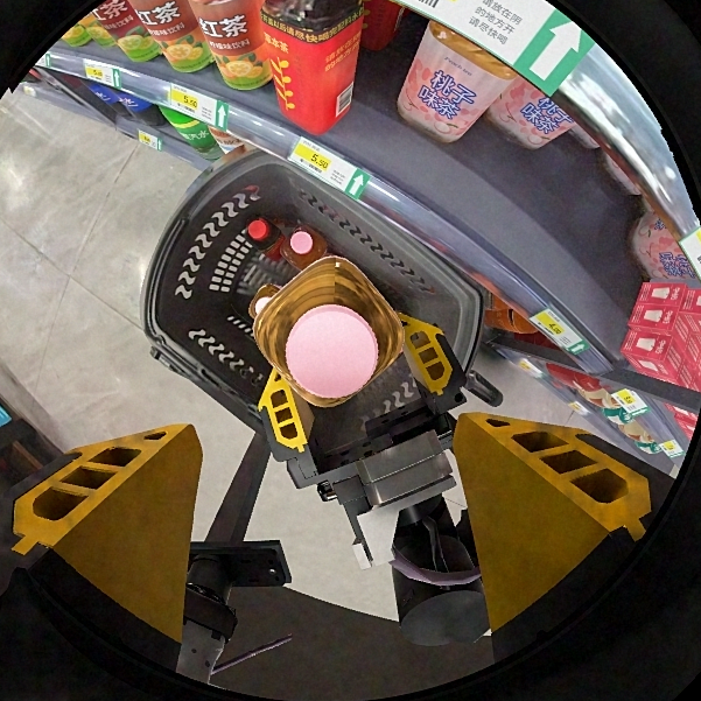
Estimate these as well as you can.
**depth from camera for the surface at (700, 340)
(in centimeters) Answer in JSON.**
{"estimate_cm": 30.3}

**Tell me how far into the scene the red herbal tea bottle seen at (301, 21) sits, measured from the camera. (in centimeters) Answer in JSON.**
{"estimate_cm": 14.9}

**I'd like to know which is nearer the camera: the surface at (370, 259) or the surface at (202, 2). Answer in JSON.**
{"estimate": "surface at (202, 2)"}

